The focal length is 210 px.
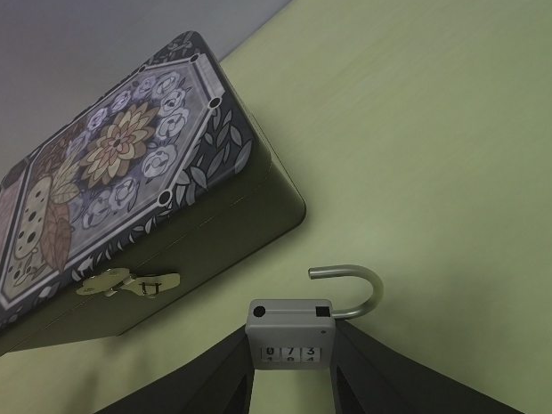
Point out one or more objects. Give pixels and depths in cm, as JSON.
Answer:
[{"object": "silver combination padlock", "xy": [285, 320], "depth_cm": 5.8}, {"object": "printed metal box", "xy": [215, 195], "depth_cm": 7.9}]

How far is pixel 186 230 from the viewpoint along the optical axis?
8.9cm

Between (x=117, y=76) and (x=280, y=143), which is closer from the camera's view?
(x=280, y=143)

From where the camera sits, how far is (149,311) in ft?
0.474

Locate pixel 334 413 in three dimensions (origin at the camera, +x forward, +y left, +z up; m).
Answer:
(0.091, -0.027, -0.092)

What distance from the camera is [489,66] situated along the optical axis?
0.385ft

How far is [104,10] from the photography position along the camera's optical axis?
0.644 feet

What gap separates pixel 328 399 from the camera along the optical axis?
0.094 metres

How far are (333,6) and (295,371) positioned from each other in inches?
11.69

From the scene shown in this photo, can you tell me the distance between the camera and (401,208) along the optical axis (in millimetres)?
110

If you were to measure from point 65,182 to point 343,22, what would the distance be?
0.240 metres

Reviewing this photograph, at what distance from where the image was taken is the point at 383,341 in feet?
0.303

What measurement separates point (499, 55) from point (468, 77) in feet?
0.069

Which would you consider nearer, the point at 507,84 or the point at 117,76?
the point at 507,84

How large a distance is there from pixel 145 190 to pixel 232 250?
0.175ft

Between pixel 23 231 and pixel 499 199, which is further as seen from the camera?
pixel 23 231

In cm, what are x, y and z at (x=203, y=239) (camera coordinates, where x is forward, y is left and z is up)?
(10.3, 3.3, -1.6)

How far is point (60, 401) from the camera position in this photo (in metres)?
0.160
